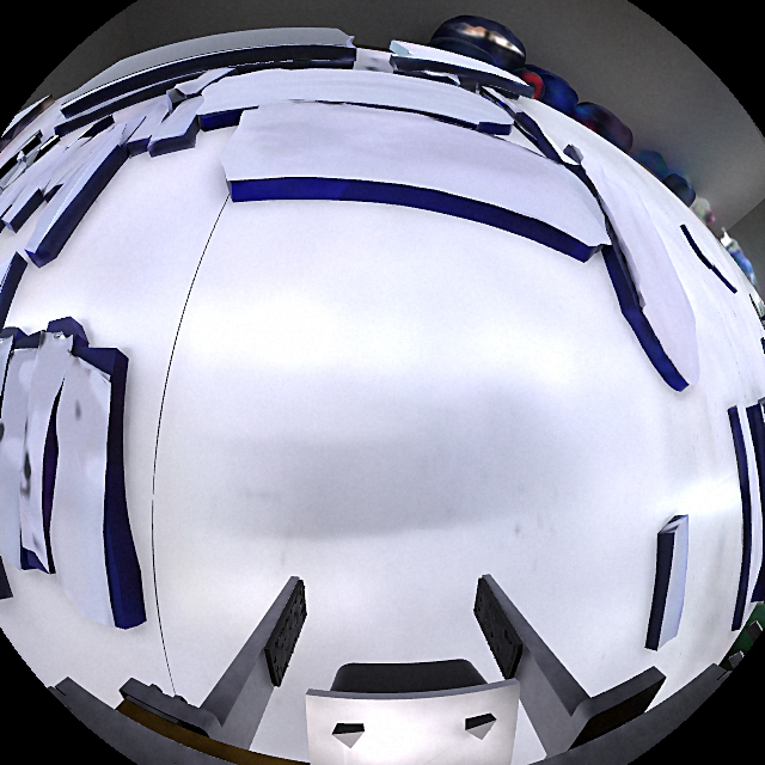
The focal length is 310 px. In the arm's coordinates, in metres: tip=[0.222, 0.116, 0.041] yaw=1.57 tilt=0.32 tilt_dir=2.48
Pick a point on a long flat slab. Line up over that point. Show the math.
Long flat slab: pixel (99, 385)
Where the gripper would land: (366, 565)
Offset right in the image ≈ -0.206 m
Offset up in the image ≈ 0.108 m
Image right, in the arm's axes = (cos(yaw), sin(yaw)) = (cos(1.57), sin(1.57)) = (0.001, 1.000)
Image up, in the arm's axes = (-sin(yaw), cos(yaw)) = (-1.000, 0.001)
Move = offset right × image right + offset up × image up = -0.206 × (0.001, 1.000) + 0.108 × (-1.000, 0.001) = (-0.108, -0.206) m
Goal = tip + move = (0.222, 0.116) + (-0.108, -0.206) = (0.114, -0.090) m
Length of the move = √((-0.108)² + (-0.206)²) = 0.233 m
Lined up already (within 0.02 m)? 0.233 ≥ 0.02, so no
